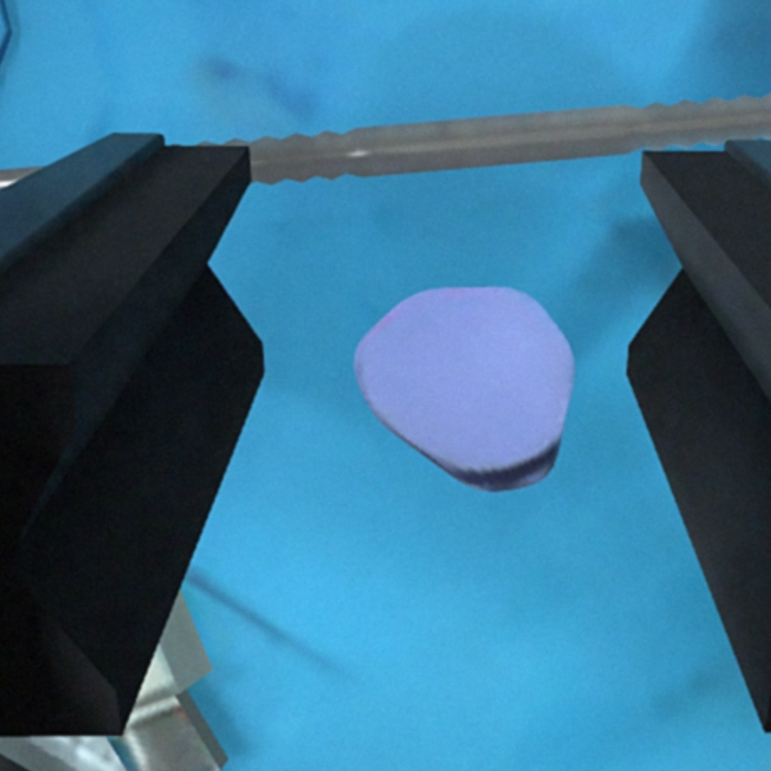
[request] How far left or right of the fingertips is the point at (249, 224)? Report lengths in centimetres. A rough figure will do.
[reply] Looks like 2 centimeters to the left.
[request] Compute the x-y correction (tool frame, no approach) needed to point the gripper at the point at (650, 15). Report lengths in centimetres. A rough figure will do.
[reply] I'd say 2 centimeters to the right and 2 centimeters up.
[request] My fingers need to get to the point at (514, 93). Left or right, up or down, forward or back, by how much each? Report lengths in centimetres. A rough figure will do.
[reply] Go 1 centimeter to the right, 1 centimeter up and 2 centimeters forward.
